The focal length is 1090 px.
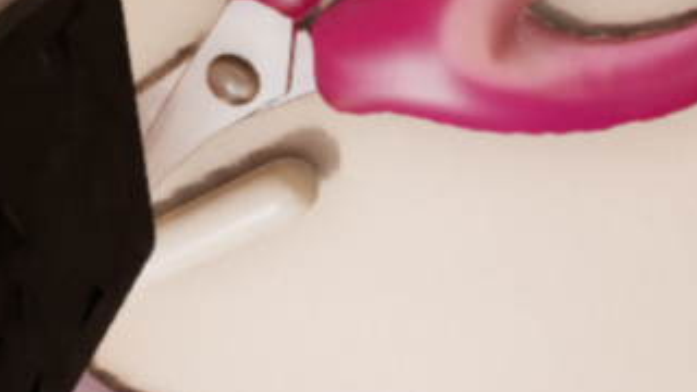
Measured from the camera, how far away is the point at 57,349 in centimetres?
6.9

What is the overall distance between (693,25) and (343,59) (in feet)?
0.17

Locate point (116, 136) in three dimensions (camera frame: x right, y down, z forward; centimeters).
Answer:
(-1.6, -0.4, 7.9)

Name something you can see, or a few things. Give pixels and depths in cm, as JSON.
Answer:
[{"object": "white handled seam ripper", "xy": [216, 231], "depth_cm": 19.4}]

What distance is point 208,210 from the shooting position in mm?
195

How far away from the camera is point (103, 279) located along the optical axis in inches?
3.05

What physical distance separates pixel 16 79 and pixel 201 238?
134 millimetres

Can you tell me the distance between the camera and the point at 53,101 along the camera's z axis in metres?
0.07

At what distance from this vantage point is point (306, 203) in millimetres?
186

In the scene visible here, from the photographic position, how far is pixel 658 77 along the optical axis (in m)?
0.15

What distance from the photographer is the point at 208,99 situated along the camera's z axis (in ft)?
0.60

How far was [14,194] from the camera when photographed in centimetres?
6.4

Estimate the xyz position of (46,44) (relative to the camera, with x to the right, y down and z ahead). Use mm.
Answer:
(-18, -9, 68)
